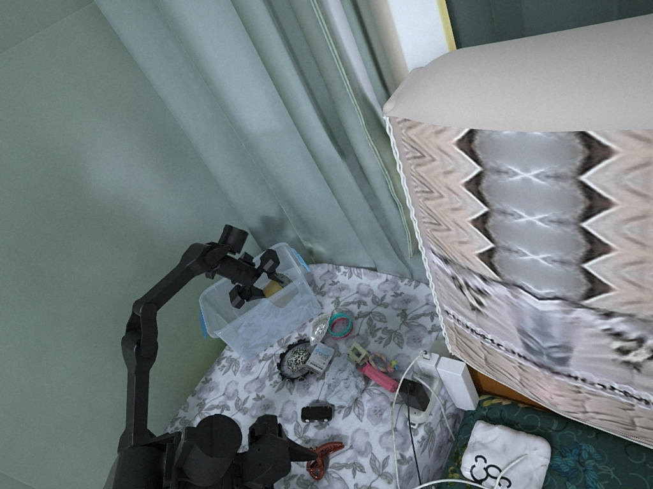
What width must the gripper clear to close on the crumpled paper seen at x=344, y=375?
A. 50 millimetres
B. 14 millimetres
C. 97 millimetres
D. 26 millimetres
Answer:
C.
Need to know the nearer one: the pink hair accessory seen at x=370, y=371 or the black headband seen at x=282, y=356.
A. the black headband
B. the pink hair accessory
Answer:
B.
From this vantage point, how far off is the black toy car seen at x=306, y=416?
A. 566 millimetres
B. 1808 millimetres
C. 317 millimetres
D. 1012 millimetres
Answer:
D.
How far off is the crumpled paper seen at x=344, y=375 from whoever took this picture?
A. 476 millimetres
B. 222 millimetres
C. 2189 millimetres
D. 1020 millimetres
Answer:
D.
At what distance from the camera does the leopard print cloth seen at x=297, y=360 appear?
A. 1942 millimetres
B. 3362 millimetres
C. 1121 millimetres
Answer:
C.
